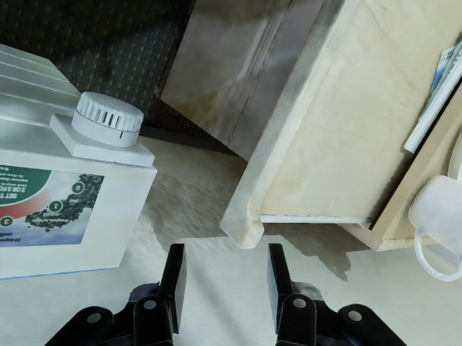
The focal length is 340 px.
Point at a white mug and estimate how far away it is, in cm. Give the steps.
Pixel: (432, 211)
Opposite edges: (435, 176), (435, 277)
Size in pixels = 277 − 176 = 101 px
True size ≈ 13.2 cm
Distance = focal length × true size ÷ size in pixels = 340 × 13.2 ÷ 101 = 44.4 cm
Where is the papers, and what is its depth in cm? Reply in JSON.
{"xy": [410, 145], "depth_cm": 45.0}
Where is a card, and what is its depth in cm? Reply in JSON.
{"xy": [448, 52], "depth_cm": 40.0}
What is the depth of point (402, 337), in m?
0.49
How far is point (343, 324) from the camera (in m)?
0.11
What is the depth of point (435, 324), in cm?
58.1
